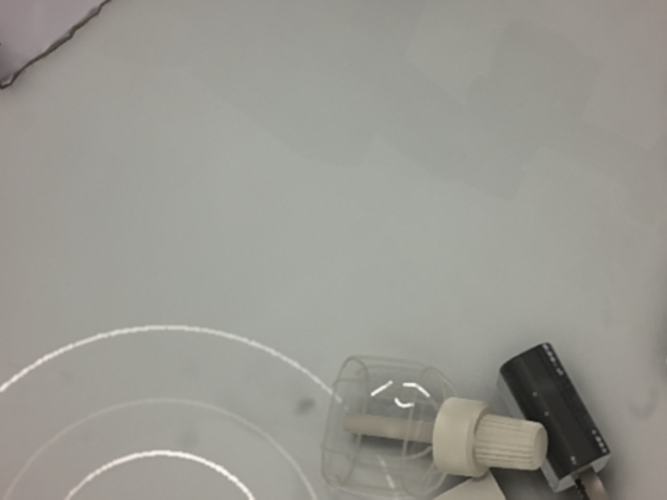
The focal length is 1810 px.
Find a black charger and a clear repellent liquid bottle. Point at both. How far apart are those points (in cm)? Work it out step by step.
Black charger: at (528, 395), depth ≈ 59.7 cm
Clear repellent liquid bottle: at (371, 441), depth ≈ 59.7 cm
Gap in the image plane ≈ 5.4 cm
Depth gap = 59.7 − 59.7 = 0.0 cm
Total distance = √(gap in the image plane² + depth gap²) = √(5.4² + 0.0²) = 5.4 cm
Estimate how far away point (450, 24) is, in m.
0.68
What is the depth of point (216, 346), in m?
0.64
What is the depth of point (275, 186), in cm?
65.7
